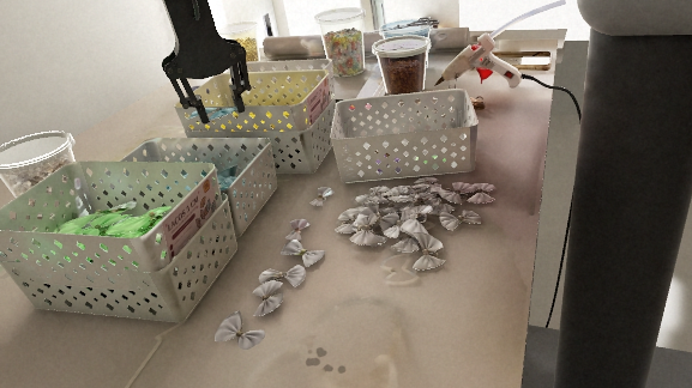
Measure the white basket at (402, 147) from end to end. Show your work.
Real size ≈ 17.5 cm
Edges: (331, 142), (477, 128)
Apparent size = √((477 − 331)² + (142 − 128)²) = 147 px
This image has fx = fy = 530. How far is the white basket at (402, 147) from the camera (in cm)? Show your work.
Distance from the camera = focal length × real size / apparent size = 530 × 17.5 / 147 = 63.1 cm
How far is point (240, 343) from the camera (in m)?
0.463
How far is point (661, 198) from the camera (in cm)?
58.0
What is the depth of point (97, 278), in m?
0.478
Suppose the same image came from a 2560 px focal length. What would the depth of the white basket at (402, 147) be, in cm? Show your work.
Distance from the camera = focal length × real size / apparent size = 2560 × 17.5 / 147 = 304.8 cm
